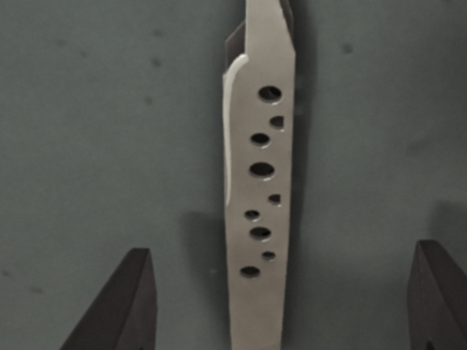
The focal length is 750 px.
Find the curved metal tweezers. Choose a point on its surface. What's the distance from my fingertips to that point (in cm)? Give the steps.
Where the fingertips would meet: at (281, 270), depth ~ 12.1 cm
Curved metal tweezers: at (265, 259), depth ~ 13.5 cm
Forward = object depth - fingertip depth = 13.5 - 12.1 = 1.4 cm
Right of the fingertips ~ -0.2 cm
Down from the fingertips ~ 0.0 cm
Distance = sqrt(forward**2 + right**2 + down**2) = sqrt(1.4**2 + (-0.2)**2 + 0.0**2) = 1.4 cm
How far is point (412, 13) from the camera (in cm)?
10.7
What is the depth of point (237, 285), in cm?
14.0
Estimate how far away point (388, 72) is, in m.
0.114
